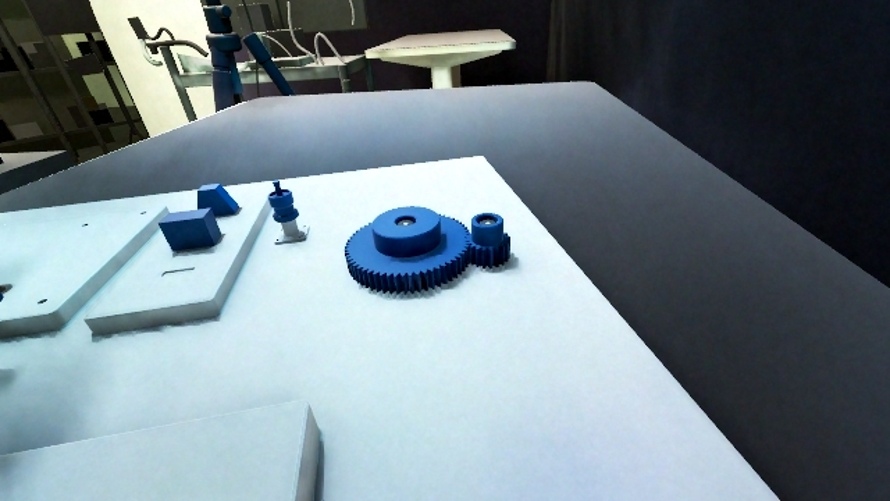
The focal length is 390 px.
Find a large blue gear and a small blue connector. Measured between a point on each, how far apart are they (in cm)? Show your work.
Large blue gear: at (416, 253), depth ~ 17.7 cm
Small blue connector: at (276, 198), depth ~ 20.4 cm
Offset in the image plane ~ 8.2 cm
Depth offset = 20.4 - 17.7 = 2.7 cm
Distance = sqrt(offset in the image plane**2 + depth offset**2) = sqrt(8.2**2 + 2.7**2) = 8.6 cm
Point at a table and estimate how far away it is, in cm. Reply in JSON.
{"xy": [410, 52], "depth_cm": 153.3}
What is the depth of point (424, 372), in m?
0.132
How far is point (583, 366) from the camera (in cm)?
13.0
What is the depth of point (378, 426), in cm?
11.6
